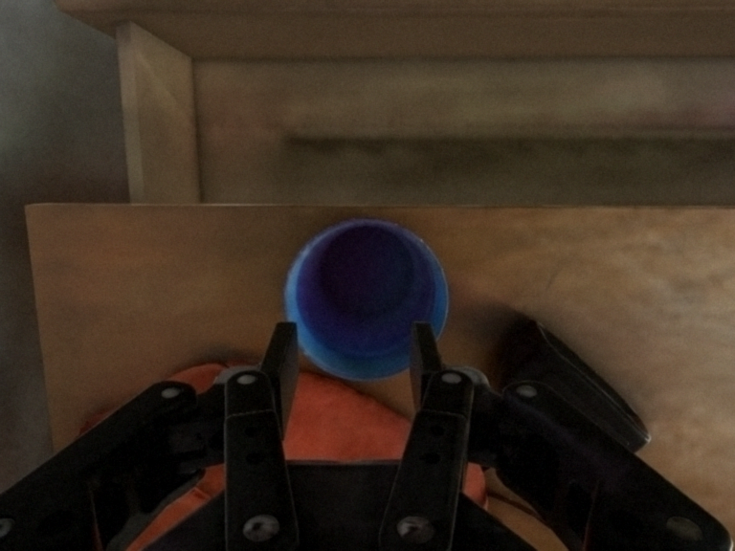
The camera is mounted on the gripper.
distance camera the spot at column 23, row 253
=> 41.7 cm.
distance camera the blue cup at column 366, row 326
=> 31.2 cm.
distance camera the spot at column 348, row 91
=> 54.0 cm.
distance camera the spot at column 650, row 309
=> 34.9 cm.
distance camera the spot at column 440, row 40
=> 46.4 cm.
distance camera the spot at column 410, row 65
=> 53.5 cm.
